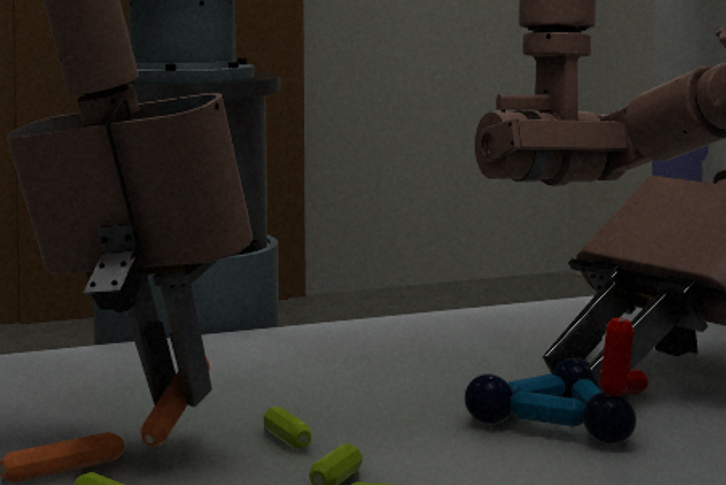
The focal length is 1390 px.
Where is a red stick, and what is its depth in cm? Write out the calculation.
Pixel: (623, 332)
Edge pixels: (612, 396), (621, 317)
Span in pixels = sqrt((621 - 612)**2 + (396 - 317)**2) = 80 px
Physical span ~ 5.2 cm
Depth = focal length * physical span / span in pixels = 1390 * 5.2 / 80 = 90.3 cm
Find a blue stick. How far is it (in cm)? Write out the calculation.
Pixel: (527, 410)
Edge pixels: (510, 403), (582, 414)
Span in pixels = sqrt((582 - 510)**2 + (414 - 403)**2) = 73 px
Physical span ~ 4.8 cm
Depth = focal length * physical span / span in pixels = 1390 * 4.8 / 73 = 91.4 cm
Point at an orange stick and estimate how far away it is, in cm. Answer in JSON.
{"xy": [169, 416], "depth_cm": 88.1}
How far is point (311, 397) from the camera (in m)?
1.033
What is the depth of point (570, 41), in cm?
134.4
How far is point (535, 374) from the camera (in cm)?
108.4
